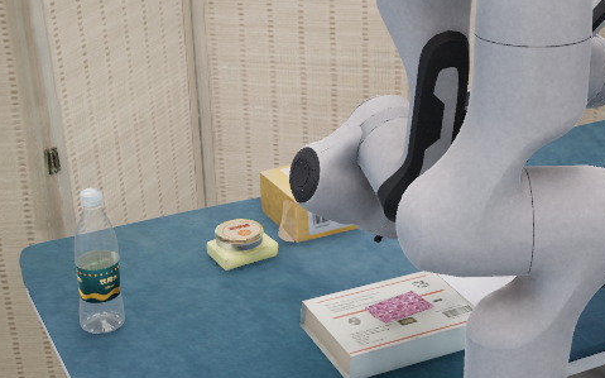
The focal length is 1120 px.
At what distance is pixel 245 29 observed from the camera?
2381mm

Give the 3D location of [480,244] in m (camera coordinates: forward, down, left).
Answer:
(1.076, 0.054, -0.172)

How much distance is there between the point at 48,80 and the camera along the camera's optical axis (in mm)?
1985

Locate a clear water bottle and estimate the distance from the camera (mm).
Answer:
[106, 310], 1595 mm

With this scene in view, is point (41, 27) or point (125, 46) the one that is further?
point (125, 46)

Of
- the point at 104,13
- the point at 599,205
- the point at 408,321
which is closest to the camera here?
the point at 599,205

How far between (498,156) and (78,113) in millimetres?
1197

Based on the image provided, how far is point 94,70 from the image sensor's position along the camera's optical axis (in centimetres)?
210.6

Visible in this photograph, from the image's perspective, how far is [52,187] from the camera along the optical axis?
2056 mm

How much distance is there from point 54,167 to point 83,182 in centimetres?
10.3

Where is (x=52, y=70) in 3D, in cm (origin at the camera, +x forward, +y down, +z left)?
(199.5, -20.8, 43.7)

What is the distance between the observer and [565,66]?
39.94 inches

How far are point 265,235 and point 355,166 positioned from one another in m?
0.474

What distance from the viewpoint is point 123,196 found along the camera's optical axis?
7.391 ft

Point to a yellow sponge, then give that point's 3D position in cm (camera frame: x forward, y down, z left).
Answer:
(245, 256), at (177.2, 10.5, 8.9)

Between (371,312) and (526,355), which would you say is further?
(371,312)

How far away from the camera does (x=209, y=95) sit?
2.458m

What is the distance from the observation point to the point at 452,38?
1.202 m

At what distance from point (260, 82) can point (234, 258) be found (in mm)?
741

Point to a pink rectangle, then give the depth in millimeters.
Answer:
(399,304), 1567 millimeters
